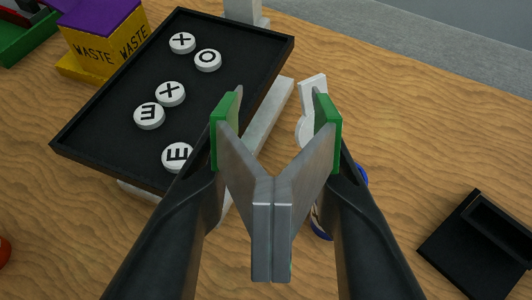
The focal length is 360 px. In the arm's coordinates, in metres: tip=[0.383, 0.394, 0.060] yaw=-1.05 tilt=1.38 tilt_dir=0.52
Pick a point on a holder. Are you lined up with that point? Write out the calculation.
Holder: at (475, 231)
Spot straight below the gripper: (276, 274)
Offset right in the picture ≈ 0.120 m
Offset up in the picture ≈ 0.028 m
Picture right, in the arm's axes = (cos(yaw), sin(yaw)) = (cos(-1.05), sin(-1.05)) = (0.498, -0.867)
Picture up, in the arm's axes = (-sin(yaw), cos(yaw)) = (0.867, 0.498)
Move = offset right × picture right + offset up × picture up = 0.120 × (0.498, -0.867) + 0.028 × (0.867, 0.498) = (0.084, -0.090) m
Goal = tip + move = (0.383, 0.394) + (0.084, -0.090) = (0.467, 0.304) m
Length of the move = √(0.084² + (-0.090)²) = 0.123 m
Lined up (within 0.02 m)? 0.123 ≥ 0.02, so no
